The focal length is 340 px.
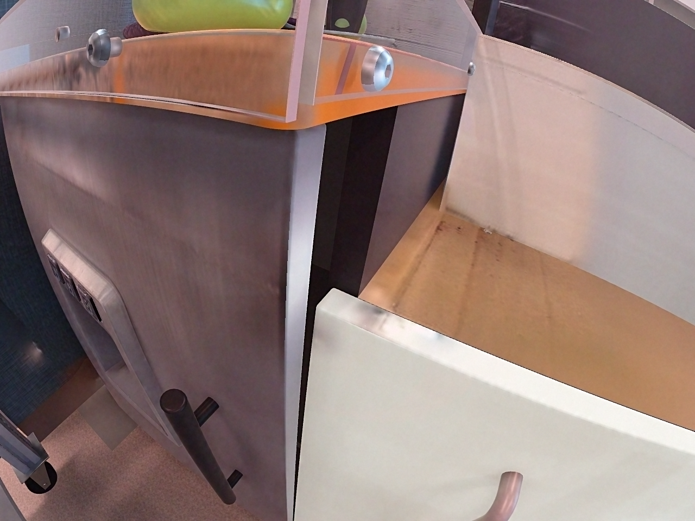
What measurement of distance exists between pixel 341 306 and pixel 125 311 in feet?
0.41

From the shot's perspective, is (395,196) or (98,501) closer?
(395,196)

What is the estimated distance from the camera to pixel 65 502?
0.930 ft

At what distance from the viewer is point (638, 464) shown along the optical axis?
0.252 feet

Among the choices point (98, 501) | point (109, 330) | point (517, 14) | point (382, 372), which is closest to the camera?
point (382, 372)

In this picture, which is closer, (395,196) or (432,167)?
(395,196)

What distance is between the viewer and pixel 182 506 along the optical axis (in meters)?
0.35

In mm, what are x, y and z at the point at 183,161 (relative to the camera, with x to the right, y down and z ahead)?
(-42, -25, 77)

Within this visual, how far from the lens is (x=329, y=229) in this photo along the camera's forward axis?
366mm

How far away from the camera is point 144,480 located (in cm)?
36.2

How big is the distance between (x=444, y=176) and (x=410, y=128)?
141 mm

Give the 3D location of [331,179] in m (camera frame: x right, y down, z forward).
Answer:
(-0.016, -0.081, 0.335)

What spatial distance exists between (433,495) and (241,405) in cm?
10.8

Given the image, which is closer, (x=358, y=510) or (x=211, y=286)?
(x=211, y=286)

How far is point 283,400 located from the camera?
0.370ft

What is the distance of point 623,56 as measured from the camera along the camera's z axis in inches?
6.29

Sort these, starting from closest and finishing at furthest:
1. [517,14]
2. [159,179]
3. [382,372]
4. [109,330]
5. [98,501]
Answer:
[159,179] < [382,372] < [109,330] < [517,14] < [98,501]

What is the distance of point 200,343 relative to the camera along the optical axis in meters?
0.12

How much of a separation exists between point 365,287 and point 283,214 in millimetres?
57

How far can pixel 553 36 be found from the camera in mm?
181

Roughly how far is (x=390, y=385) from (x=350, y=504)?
0.522ft

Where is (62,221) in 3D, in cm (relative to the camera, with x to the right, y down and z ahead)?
(-17.1, -2.4, 15.2)

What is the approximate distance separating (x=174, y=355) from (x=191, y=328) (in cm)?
4.1
